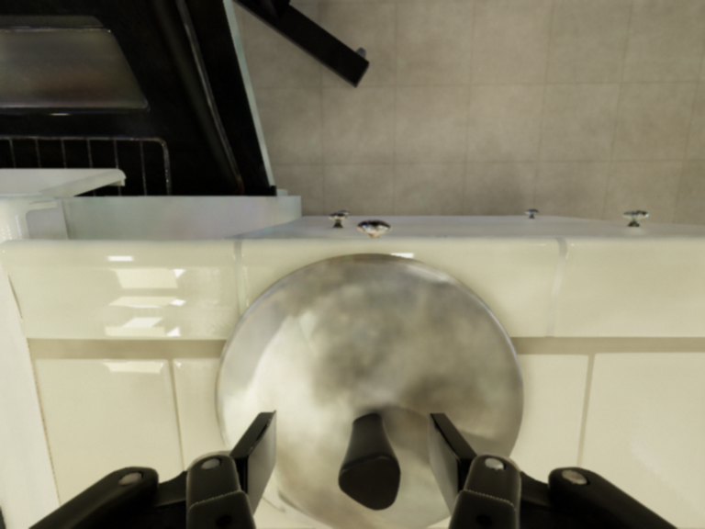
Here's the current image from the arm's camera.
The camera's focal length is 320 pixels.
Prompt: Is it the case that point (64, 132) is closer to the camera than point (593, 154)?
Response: Yes

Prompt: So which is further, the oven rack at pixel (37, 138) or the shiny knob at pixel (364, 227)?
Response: In terms of distance to the camera, between the oven rack at pixel (37, 138) and the shiny knob at pixel (364, 227) the larger belongs to the oven rack.

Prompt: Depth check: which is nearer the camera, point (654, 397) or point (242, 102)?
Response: Checking point (654, 397) against point (242, 102), the one with less depth is point (654, 397).

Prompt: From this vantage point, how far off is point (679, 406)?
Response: Point (679, 406) has a depth from the camera of 167 millimetres.

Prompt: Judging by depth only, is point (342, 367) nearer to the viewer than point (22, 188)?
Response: Yes

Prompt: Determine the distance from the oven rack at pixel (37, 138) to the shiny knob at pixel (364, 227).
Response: The 3D distance between the oven rack at pixel (37, 138) and the shiny knob at pixel (364, 227) comes to 517 millimetres.

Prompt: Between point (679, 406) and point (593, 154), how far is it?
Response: Measured point to point, point (593, 154) and point (679, 406) are 1111 millimetres apart.

